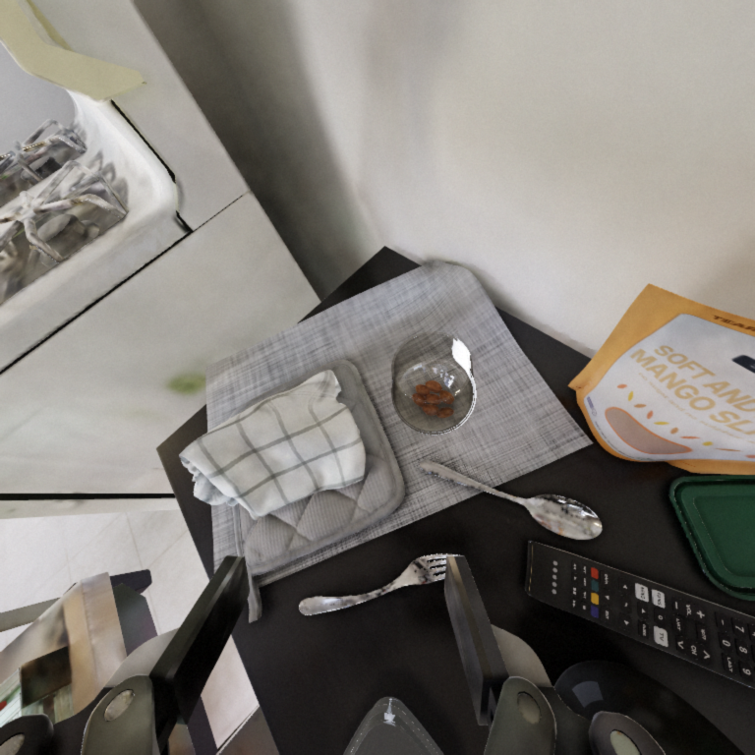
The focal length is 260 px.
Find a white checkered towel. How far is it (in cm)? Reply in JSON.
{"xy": [281, 451], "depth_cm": 26.7}
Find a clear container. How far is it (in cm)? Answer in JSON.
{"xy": [425, 356], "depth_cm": 30.0}
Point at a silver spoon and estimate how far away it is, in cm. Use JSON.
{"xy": [583, 524], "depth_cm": 23.7}
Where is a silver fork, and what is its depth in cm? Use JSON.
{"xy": [422, 569], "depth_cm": 25.5}
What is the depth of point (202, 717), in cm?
72.9
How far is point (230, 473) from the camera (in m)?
0.256
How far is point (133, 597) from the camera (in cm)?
38.2
